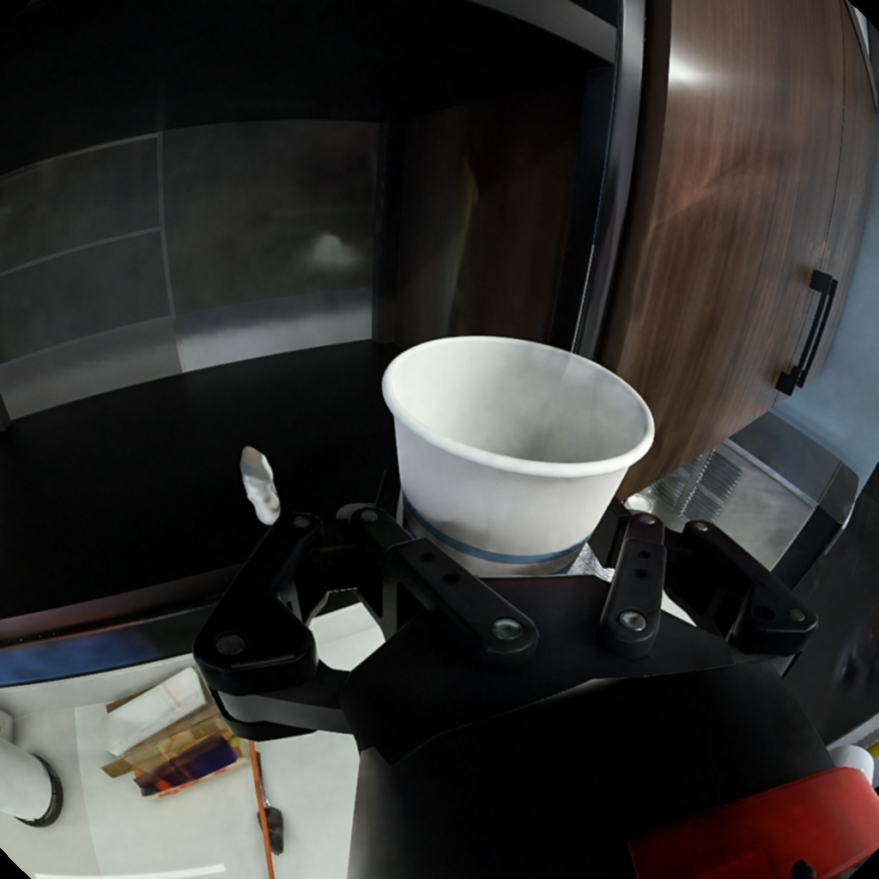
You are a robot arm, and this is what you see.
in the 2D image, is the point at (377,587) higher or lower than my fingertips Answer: Lower
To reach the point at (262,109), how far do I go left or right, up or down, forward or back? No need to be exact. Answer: Left by 18cm, then up by 27cm, then forward by 20cm
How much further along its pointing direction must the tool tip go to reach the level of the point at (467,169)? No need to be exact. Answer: Approx. 21cm
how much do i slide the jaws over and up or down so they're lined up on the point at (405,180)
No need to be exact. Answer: Left by 5cm, then up by 22cm
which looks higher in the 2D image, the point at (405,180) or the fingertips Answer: The point at (405,180)
